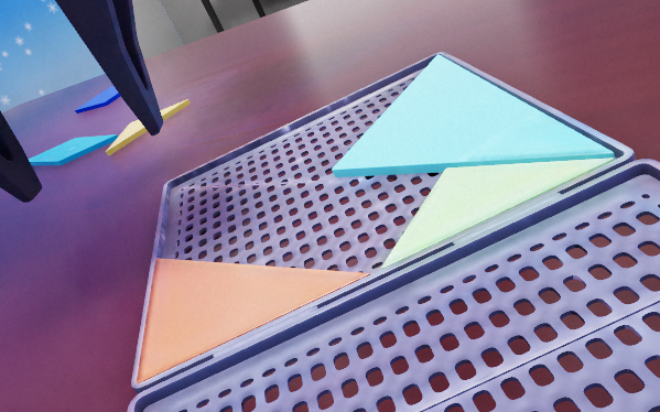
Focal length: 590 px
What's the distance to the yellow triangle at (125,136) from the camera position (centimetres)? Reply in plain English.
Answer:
I'd say 40.2 cm.
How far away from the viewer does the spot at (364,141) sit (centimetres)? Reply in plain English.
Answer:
About 23.0 cm.
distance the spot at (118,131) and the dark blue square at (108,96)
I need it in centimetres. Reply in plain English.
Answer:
Estimated: 13.9 cm.
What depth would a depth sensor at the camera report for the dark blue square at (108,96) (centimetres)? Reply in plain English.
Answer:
It's 55.8 cm away.
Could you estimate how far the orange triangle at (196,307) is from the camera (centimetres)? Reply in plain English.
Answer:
Approximately 17.6 cm.
